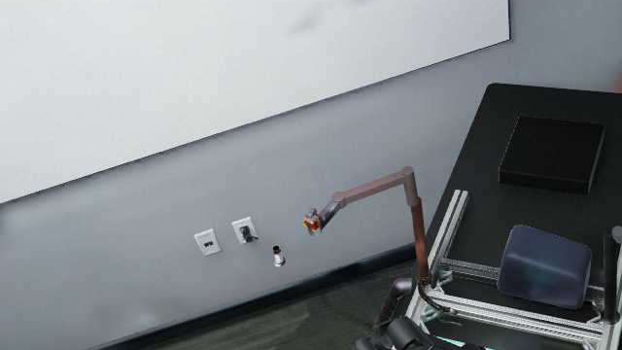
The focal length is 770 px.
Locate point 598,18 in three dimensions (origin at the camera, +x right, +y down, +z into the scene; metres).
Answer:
(0.946, -0.512, 2.558)

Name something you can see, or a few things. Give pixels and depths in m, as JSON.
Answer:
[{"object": "dark blue case", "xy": [538, 274], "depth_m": 1.804}]

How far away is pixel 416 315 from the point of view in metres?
1.93

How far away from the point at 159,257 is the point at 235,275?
0.32 metres

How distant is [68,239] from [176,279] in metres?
0.44

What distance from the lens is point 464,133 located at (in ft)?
9.00

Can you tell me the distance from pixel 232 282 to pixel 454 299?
1222 mm

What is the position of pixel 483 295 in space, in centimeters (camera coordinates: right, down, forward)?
(44.5, 31.0, 196.8)

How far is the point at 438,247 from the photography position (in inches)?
81.89

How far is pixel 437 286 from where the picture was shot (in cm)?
197.8

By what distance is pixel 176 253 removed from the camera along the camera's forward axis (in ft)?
9.14

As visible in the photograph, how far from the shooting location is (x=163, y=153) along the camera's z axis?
8.165ft

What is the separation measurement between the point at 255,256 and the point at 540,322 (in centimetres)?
130.5

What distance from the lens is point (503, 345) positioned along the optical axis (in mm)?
1849

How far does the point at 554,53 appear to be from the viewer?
102.69 inches

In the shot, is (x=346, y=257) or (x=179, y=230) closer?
(x=179, y=230)

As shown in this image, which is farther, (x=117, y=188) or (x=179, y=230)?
(x=179, y=230)

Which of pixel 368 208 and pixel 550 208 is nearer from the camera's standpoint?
pixel 550 208
